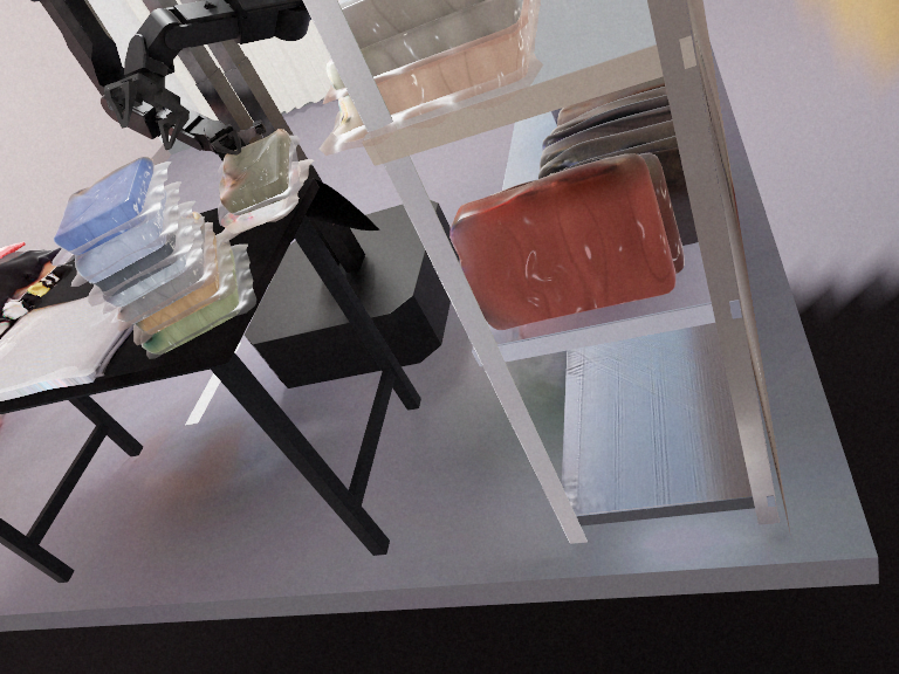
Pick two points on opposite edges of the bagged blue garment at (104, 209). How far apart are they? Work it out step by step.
Actual size ≈ 21.6 cm
Opposite edges: (55, 234), (167, 178)
Size in pixels = √((167 − 55)² + (234 − 178)²) = 125 px
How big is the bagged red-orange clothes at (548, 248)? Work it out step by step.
Actual size ≈ 29.8 cm
Opposite edges: (463, 271), (662, 219)
Size in pixels = √((662 − 463)² + (271 − 219)²) = 206 px
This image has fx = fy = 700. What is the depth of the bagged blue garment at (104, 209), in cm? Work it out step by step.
Depth = focal length × actual size ÷ size in pixels = 700 × 21.6 ÷ 125 = 121.0 cm
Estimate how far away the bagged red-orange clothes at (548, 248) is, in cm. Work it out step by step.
Depth = focal length × actual size ÷ size in pixels = 700 × 29.8 ÷ 206 = 101.3 cm
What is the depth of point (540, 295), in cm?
109.9
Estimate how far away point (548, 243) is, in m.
1.032
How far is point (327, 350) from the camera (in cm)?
214.5
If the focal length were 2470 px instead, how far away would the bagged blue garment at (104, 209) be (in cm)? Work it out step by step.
Depth = focal length × actual size ÷ size in pixels = 2470 × 21.6 ÷ 125 = 426.8 cm
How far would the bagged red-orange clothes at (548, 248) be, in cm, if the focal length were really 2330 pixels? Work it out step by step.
Depth = focal length × actual size ÷ size in pixels = 2330 × 29.8 ÷ 206 = 337.1 cm
